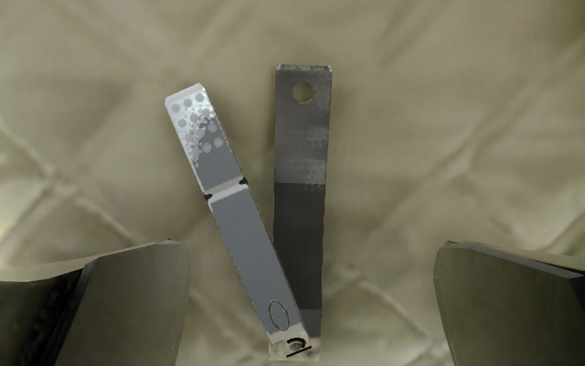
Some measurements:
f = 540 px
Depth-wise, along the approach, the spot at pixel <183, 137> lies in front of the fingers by 1.7 cm.
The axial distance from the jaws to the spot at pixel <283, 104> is 2.4 cm.
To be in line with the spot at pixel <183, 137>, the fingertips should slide 2.9 cm to the left.
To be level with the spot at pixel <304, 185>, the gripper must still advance 1.4 cm.
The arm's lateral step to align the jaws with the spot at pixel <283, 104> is 0.6 cm to the left.
